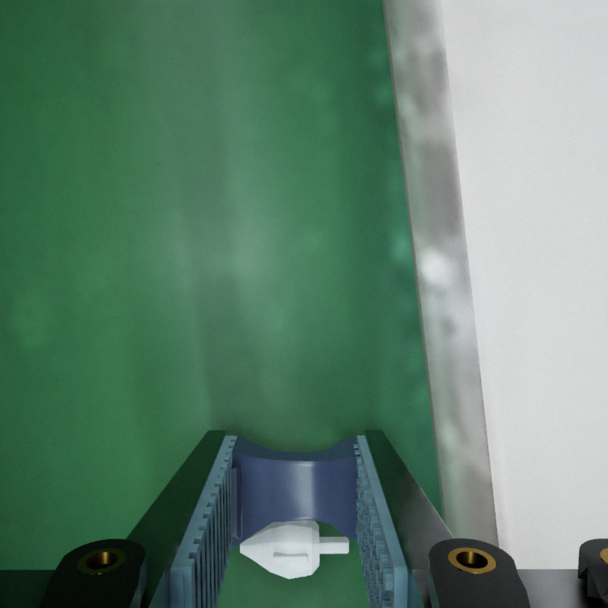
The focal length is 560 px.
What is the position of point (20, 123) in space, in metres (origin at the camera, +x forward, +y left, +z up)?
(0.146, 0.074, 0.047)

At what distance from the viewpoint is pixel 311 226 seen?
0.488 ft

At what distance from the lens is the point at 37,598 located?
0.072m

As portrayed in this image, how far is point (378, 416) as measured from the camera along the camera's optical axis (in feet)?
0.506

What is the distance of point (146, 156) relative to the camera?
5.77 inches

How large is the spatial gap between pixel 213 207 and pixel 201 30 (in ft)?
0.147

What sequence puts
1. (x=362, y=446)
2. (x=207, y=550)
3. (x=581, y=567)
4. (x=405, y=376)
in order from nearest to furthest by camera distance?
(x=581, y=567), (x=207, y=550), (x=362, y=446), (x=405, y=376)

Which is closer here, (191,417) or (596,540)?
(596,540)

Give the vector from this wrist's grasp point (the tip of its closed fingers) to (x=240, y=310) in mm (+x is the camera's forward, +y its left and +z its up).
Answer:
(11, 15, 42)

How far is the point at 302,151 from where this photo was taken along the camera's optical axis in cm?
14.7

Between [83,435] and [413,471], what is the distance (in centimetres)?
9.2

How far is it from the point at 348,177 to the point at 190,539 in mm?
96

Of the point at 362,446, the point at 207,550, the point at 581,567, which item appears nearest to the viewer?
the point at 581,567

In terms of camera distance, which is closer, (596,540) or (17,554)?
(596,540)

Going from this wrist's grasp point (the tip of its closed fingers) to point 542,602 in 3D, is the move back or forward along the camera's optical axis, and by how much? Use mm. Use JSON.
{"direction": "back", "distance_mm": 69}

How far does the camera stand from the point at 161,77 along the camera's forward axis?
0.145 m

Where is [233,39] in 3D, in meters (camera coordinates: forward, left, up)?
(0.144, 0.018, 0.068)

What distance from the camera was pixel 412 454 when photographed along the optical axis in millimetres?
155

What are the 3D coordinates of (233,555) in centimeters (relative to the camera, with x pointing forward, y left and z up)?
(15.8, 2.0, -7.1)

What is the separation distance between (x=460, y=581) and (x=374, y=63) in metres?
0.123

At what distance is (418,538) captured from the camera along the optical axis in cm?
8.9

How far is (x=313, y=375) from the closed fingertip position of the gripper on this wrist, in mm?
28

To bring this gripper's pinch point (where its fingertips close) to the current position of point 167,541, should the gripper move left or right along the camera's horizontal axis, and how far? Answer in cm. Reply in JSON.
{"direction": "left", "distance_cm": 1.9}

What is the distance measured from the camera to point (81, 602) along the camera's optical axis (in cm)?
6.5

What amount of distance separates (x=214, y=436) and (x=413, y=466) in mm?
57

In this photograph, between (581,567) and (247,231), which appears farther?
(247,231)

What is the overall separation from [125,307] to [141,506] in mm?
56
